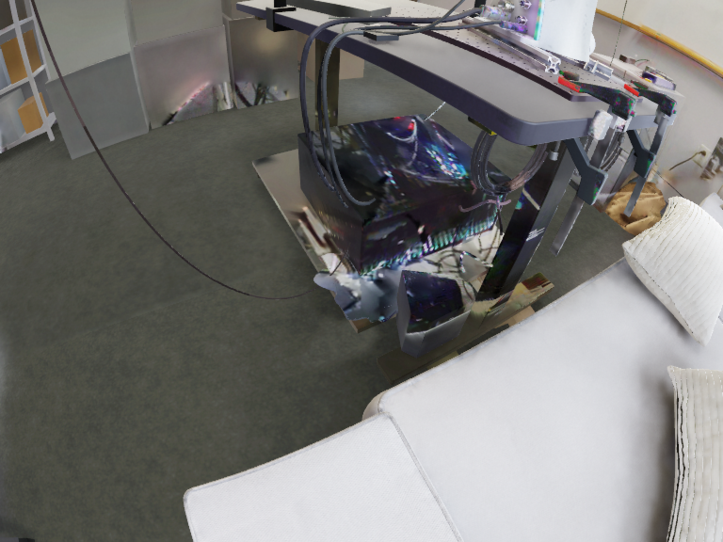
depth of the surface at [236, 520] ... 0.273 m.
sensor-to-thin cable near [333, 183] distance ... 0.709 m.
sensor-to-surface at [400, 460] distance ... 0.326 m.
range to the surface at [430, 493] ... 0.303 m.
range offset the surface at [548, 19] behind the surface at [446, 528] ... 0.124 m.
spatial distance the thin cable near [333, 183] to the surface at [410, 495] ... 0.579 m.
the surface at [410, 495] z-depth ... 0.300 m.
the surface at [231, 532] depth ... 0.264 m.
